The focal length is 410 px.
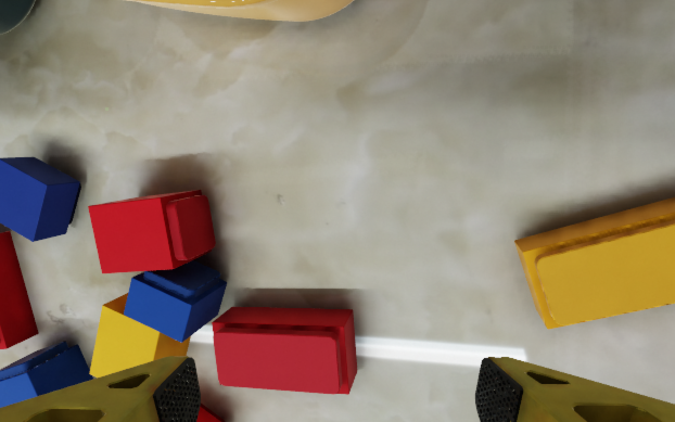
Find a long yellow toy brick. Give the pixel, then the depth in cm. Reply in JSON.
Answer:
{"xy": [633, 273], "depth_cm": 14.4}

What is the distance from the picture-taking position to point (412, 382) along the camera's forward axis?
19.5 centimetres

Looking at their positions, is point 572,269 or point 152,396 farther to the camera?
point 572,269

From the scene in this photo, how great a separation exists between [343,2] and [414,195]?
83mm

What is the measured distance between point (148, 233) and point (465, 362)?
152 mm

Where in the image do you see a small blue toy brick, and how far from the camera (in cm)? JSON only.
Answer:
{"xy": [28, 213], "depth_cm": 20.4}

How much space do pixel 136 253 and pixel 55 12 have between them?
0.440 feet

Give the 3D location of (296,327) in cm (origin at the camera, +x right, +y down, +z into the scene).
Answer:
(-1.8, 5.1, 18.3)

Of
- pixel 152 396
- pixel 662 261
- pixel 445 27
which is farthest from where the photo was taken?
pixel 445 27

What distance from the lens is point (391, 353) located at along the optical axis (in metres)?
0.195

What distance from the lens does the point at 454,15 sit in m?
0.166

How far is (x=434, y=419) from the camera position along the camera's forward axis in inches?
7.68

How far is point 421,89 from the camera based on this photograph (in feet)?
0.570

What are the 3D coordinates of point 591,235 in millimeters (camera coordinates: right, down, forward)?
(91, 9, 149)

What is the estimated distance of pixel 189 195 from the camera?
0.196 meters

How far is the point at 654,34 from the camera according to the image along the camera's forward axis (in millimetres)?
151

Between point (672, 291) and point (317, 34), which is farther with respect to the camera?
point (317, 34)

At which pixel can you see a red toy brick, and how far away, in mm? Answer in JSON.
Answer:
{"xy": [263, 341], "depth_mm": 183}

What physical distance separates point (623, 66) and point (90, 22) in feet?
0.783

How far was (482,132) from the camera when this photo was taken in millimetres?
171
